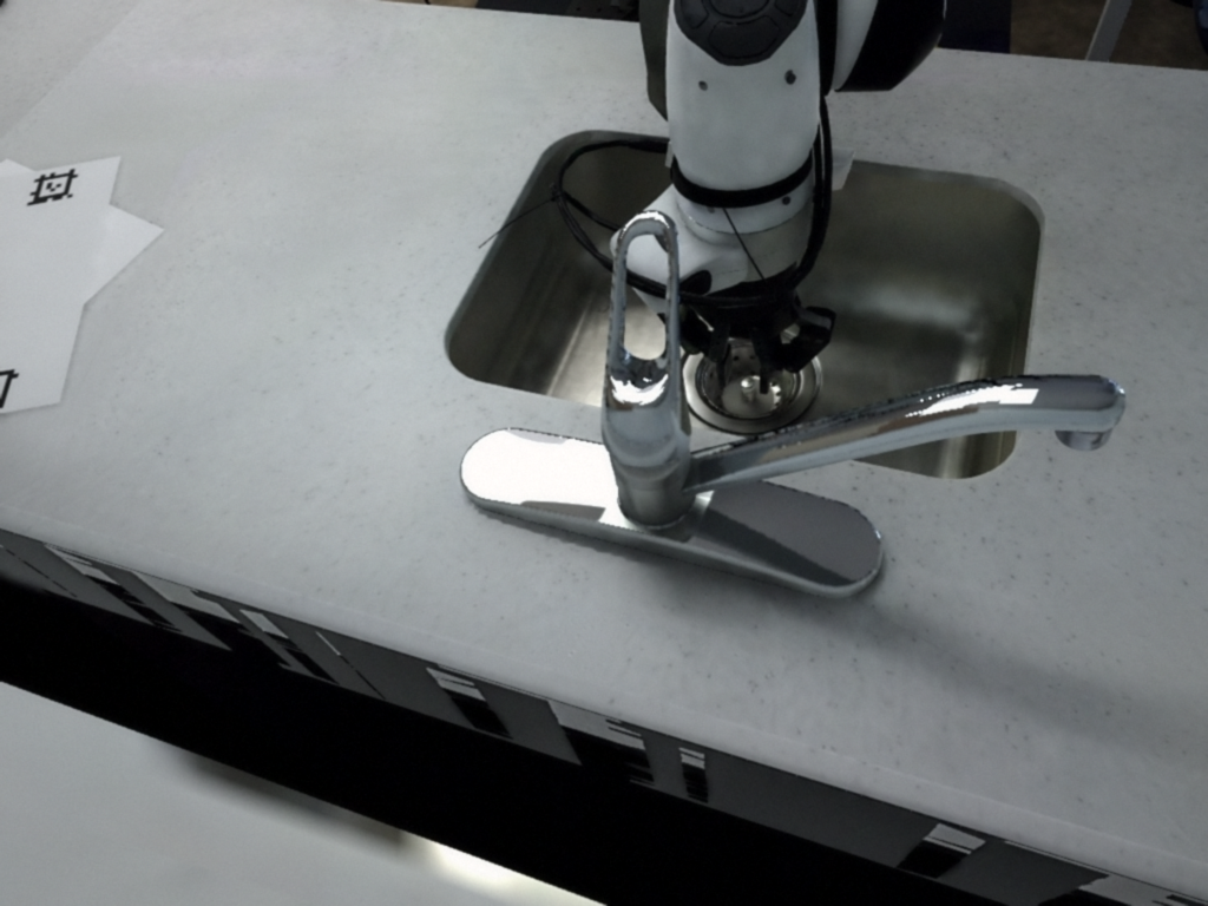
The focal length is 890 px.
depth from camera for the chrome tap spout near x=920, y=420
(in cm) Just the number.
39.3

What's the minimum gripper opening that fits around the tap handle near x=630, y=408 (cm)? Just the number.
3.7

how long is the thing, the tap handle near x=630, y=408
(in cm) Just the number.
13.0

how far between the tap handle near x=630, y=408 and the chrome tap spout near x=920, y=420
(in cm) Just the number.
13.7

